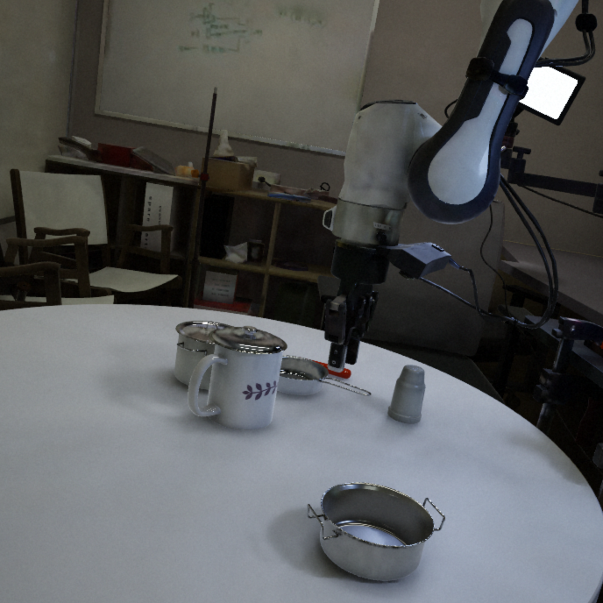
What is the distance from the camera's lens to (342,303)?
0.844 meters

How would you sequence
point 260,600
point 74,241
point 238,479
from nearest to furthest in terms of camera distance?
point 260,600 → point 238,479 → point 74,241

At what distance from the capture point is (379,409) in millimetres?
927

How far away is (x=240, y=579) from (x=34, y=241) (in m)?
2.065

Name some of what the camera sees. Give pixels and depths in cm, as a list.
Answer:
- steel lid (273, 344): 79.0 cm
- low steel pot (384, 525): 63.2 cm
- small steel pan (307, 382): 92.1 cm
- white mug (234, 382): 77.6 cm
- armchair (142, 282): 278.5 cm

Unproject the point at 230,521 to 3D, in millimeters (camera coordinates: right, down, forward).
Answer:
(-64, 198, 605)

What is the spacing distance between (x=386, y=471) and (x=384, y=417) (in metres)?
0.158

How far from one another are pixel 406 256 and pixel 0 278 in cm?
179.4

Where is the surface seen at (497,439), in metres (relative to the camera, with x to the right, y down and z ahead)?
(0.260, 0.183, 0.893)

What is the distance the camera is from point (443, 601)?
0.543 meters

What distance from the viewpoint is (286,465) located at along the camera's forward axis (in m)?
0.724

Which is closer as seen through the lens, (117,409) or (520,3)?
(520,3)

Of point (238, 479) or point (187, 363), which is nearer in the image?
point (238, 479)

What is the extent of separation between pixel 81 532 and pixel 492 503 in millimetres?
420

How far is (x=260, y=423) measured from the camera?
0.798 m

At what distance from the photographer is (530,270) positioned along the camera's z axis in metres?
2.505

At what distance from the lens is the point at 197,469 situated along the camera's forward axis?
68.5cm

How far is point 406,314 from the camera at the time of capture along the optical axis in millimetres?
2220
